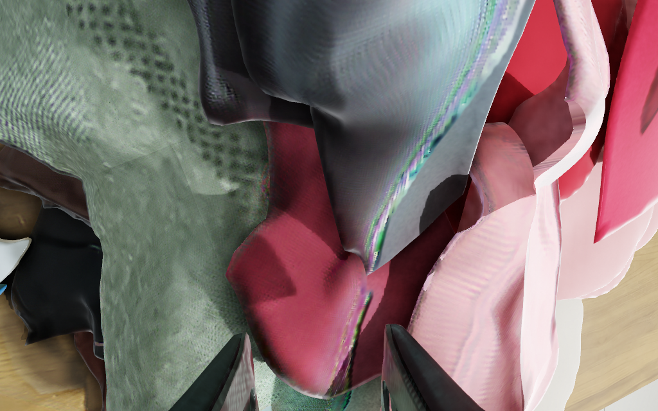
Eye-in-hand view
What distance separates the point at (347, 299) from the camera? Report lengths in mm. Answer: About 121 mm.
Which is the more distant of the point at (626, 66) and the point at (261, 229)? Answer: The farther one is the point at (626, 66).
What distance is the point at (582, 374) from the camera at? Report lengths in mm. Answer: Somewhere near 533 mm.
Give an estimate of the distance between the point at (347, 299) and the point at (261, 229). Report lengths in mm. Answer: I'd say 33 mm.
